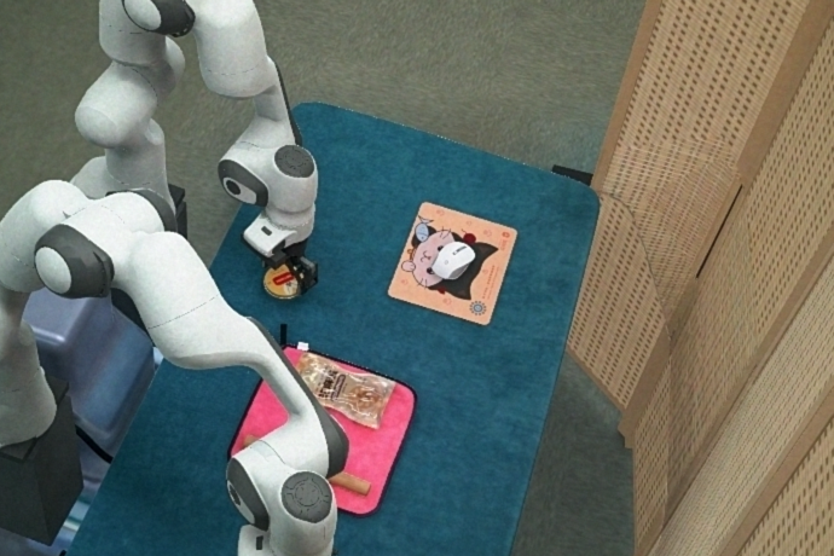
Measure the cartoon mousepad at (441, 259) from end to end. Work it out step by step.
Actual size ~ 20.2 cm
Edges: (405, 248), (502, 278)
Apparent size = sqrt((502 - 405)**2 + (278 - 248)**2) = 102 px
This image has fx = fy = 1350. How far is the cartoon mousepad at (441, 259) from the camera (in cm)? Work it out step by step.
Depth = focal length * actual size / apparent size = 1350 * 20.2 / 102 = 267.4 cm
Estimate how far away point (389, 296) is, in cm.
260.0
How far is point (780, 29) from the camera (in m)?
2.361
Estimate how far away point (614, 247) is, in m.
3.050
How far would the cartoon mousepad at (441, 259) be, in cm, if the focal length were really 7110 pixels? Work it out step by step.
Depth = focal length * actual size / apparent size = 7110 * 20.2 / 102 = 1408.1 cm
